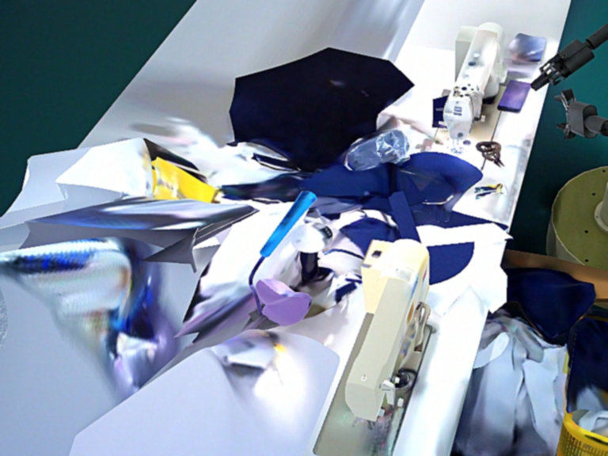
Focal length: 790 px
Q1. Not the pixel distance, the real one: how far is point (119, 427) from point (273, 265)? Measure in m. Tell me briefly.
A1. I get 0.59 meters.

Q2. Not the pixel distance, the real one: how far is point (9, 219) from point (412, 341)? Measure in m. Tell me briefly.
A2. I get 1.34 meters.

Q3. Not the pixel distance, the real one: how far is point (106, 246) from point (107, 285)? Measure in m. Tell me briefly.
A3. I get 0.14 meters.

